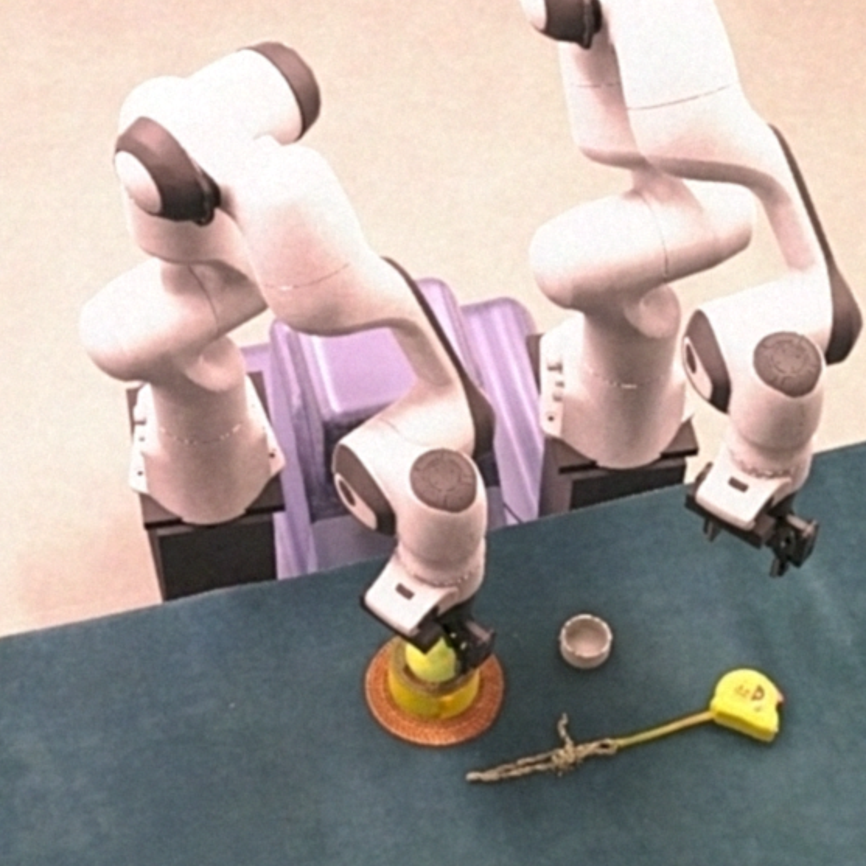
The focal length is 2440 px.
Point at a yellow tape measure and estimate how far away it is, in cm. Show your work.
Location: (757, 717)
Opposite edges: (717, 689), (775, 712)
Span in the image = sqrt((775 - 717)^2 + (712 - 689)^2) = 62 px
Real span ≈ 6.8 cm
Depth = focal length * real span / span in the image = 2440 * 6.8 / 62 = 267.6 cm
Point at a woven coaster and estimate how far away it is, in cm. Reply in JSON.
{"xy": [474, 719], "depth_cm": 272.7}
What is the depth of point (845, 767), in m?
2.679
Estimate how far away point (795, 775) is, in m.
2.676
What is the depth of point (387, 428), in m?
2.470
